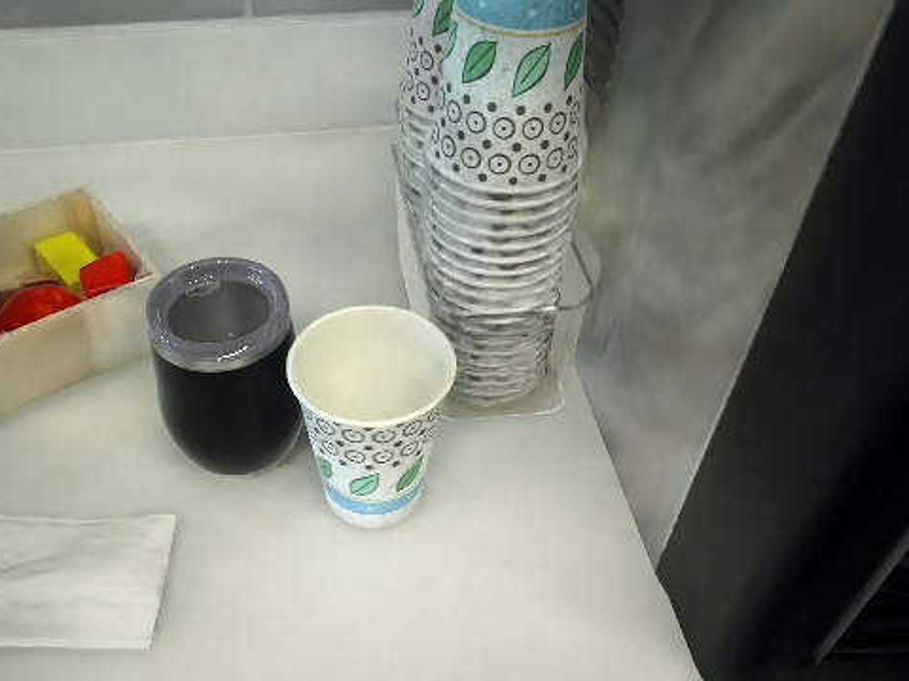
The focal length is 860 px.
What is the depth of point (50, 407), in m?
0.577
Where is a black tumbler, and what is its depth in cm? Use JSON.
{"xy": [230, 437], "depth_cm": 48.9}
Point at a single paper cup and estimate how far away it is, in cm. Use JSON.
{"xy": [366, 405], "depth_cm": 53.1}
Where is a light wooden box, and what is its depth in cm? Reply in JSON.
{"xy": [0, 258], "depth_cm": 64.2}
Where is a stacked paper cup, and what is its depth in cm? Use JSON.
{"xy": [512, 52], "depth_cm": 41.0}
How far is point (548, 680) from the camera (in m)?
0.453
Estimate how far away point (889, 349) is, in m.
0.285
